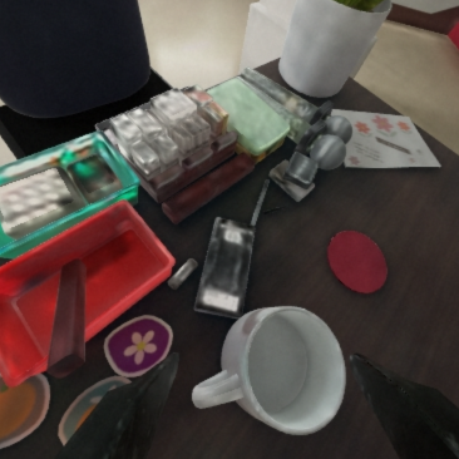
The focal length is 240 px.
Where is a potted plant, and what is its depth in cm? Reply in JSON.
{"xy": [316, 58], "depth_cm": 43.7}
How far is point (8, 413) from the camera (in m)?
0.21
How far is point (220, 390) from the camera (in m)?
0.18
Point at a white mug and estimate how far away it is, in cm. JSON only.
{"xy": [301, 353], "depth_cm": 26.8}
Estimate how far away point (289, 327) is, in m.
0.28
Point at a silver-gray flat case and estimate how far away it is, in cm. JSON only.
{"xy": [228, 237], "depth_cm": 30.3}
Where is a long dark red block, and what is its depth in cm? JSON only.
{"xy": [213, 181], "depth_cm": 33.2}
